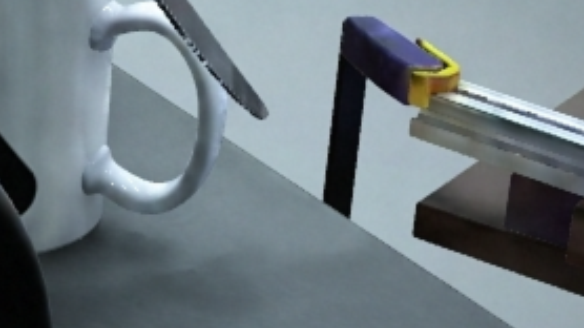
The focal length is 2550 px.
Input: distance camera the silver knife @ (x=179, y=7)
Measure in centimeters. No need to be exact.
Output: About 69cm
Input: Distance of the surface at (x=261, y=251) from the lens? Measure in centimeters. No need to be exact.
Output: About 90cm
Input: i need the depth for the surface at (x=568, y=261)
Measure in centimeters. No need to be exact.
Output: About 116cm
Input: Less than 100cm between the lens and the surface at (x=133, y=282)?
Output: Yes
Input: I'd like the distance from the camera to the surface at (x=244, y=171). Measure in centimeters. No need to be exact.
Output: About 95cm
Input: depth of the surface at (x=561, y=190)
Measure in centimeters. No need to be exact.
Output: About 117cm
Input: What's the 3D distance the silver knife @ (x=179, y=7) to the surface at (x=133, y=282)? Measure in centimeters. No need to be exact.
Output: About 20cm
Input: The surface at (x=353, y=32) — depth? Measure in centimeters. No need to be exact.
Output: About 123cm
